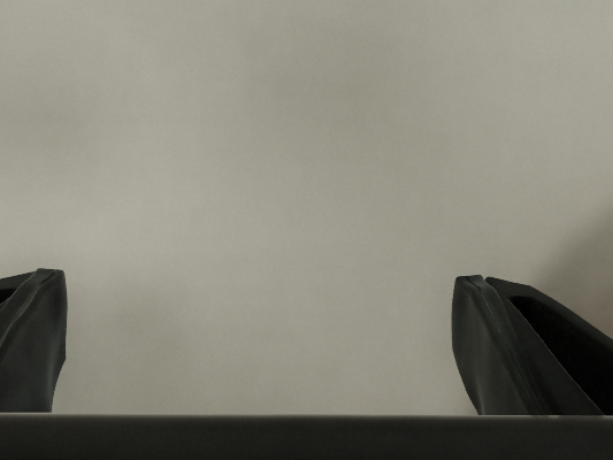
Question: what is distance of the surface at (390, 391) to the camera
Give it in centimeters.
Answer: Its depth is about 17.7 centimeters.

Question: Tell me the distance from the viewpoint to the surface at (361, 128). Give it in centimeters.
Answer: Around 18.5 centimeters.

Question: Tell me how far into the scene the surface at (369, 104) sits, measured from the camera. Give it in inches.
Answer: Depth: 7.3 inches.

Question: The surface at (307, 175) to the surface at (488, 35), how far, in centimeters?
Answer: Looks like 4.9 centimeters.

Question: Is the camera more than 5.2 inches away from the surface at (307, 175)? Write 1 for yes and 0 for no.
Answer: 1

